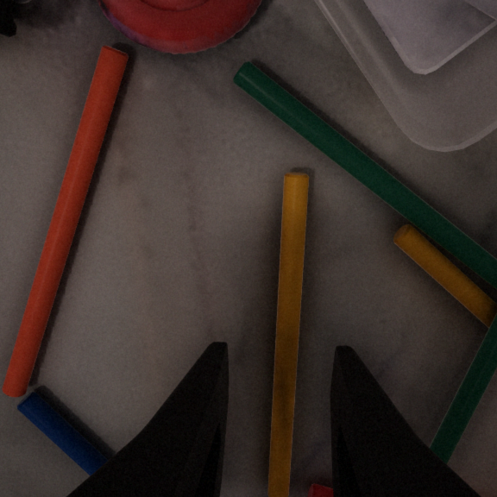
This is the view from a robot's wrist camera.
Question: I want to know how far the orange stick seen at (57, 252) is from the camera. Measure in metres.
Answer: 0.109 metres

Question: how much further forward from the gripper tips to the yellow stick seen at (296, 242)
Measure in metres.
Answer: 0.013 metres

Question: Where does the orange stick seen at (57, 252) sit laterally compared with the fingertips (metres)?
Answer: Left: 0.044 metres

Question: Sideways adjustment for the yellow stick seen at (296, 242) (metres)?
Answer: Right: 0.003 metres

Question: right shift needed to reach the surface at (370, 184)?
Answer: Yep

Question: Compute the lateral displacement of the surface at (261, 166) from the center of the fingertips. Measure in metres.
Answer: Left: 0.004 metres

